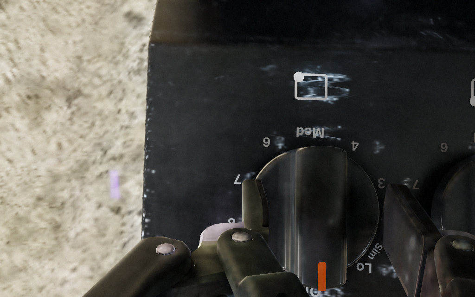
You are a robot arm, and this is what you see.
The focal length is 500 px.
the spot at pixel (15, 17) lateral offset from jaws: left: 0.186 m
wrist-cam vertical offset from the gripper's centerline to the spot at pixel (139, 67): up: 0.012 m
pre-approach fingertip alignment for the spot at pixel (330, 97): right: 0.009 m and up: 0.026 m
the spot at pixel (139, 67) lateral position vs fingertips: left: 0.097 m
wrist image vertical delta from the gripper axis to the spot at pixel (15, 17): up: 0.042 m
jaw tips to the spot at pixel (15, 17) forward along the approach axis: 0.198 m
